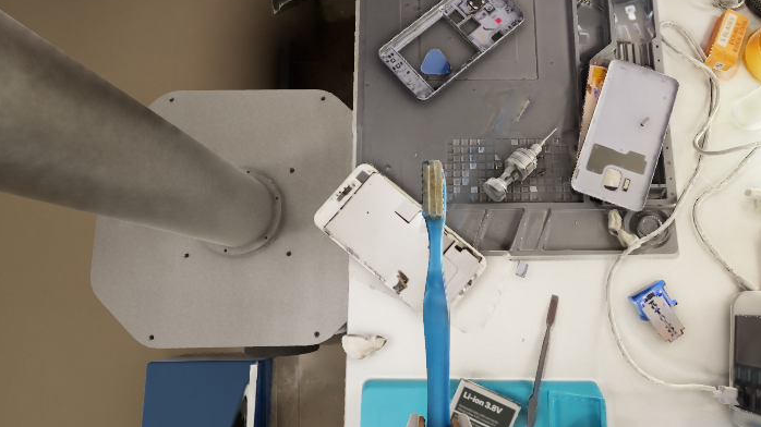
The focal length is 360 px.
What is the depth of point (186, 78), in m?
1.21
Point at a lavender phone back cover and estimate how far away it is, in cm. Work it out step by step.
Location: (638, 92)
Edges: (589, 123), (661, 146)
Size in pixels = sqrt((661 - 589)^2 + (146 - 123)^2) = 76 px
Physical size: about 7.1 cm
Depth = focal length * physical size / size in pixels = 360 * 7.1 / 76 = 33.6 cm
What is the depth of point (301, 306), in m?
0.75
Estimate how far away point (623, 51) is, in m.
0.37
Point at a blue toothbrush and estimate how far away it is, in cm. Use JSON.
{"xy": [436, 326], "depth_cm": 15.9}
